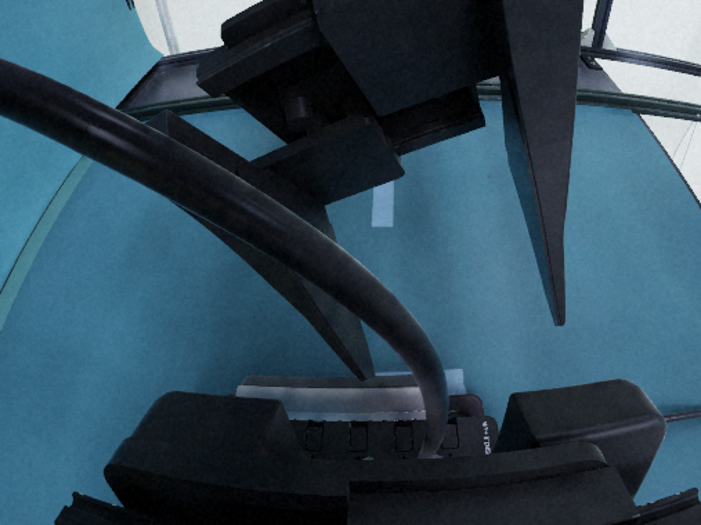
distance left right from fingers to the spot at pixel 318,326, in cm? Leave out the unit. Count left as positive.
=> 2.9
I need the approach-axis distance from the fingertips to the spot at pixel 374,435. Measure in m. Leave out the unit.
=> 0.027
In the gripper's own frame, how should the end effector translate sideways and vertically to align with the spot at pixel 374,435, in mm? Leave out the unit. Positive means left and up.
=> [13, -11]
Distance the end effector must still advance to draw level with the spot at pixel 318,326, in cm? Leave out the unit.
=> 1.4
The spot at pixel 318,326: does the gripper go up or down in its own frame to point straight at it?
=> up
